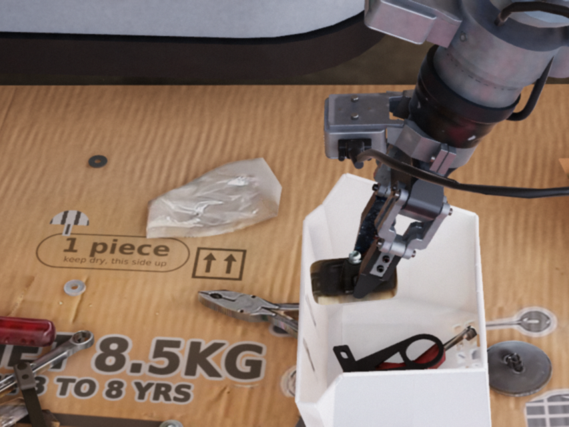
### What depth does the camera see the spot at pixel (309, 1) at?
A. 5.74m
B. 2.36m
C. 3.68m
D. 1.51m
D. 1.51m

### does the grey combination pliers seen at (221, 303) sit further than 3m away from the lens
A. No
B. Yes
A. No

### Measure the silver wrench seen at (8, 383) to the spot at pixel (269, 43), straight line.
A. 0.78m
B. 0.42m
B. 0.42m

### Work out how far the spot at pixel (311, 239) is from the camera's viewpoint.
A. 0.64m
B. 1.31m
B. 1.31m

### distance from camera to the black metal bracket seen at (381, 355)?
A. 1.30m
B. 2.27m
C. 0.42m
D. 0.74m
A. 1.30m

